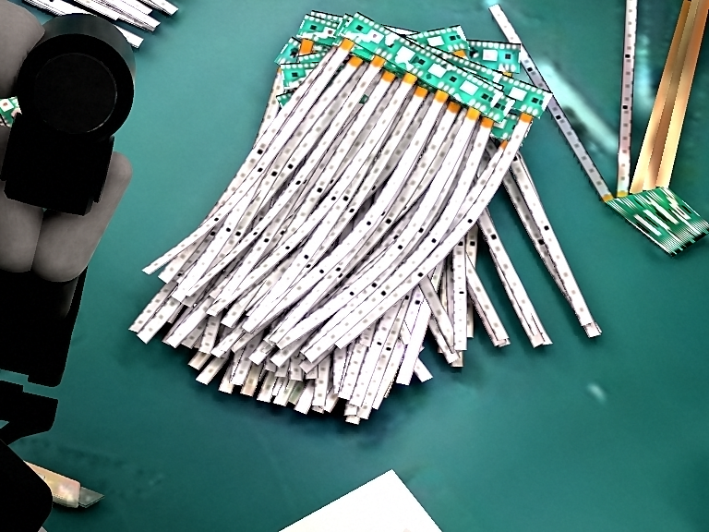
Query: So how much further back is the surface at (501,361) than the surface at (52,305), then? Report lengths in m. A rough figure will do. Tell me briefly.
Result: About 0.3m.
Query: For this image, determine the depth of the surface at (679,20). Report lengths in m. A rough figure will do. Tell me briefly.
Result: About 2.0m.
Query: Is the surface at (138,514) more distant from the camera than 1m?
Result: yep
